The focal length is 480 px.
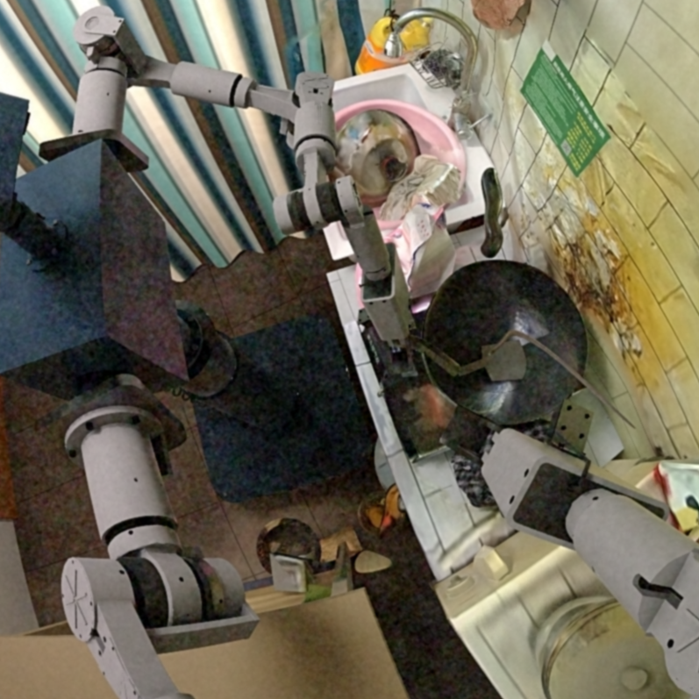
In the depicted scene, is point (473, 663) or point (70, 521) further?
point (70, 521)

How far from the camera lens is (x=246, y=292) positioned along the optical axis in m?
1.923

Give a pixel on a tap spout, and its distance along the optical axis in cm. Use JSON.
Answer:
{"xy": [402, 21], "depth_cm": 80.2}

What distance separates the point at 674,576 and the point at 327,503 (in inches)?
63.55

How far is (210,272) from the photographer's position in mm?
1965

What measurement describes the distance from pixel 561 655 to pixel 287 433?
112.0 centimetres

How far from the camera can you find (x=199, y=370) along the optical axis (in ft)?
2.697

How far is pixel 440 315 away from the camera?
0.872m

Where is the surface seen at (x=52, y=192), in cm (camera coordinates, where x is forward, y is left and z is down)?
(50.6, 37.7, -17.9)

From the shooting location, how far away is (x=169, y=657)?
578mm

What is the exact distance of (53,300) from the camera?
462 millimetres

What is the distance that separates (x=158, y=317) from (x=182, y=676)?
0.515 metres

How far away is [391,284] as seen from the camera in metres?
0.598

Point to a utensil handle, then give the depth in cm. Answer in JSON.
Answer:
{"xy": [495, 366], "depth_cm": 85.9}

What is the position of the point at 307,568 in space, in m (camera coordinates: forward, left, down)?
(1.133, 0.112, 0.551)

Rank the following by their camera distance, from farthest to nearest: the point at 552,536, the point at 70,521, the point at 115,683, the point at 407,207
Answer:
the point at 70,521, the point at 407,207, the point at 115,683, the point at 552,536

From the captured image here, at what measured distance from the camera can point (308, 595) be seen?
3.622 ft

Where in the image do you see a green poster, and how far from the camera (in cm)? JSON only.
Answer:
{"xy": [548, 78], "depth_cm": 66.5}

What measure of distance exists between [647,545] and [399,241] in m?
0.862

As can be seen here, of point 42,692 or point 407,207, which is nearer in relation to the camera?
point 42,692
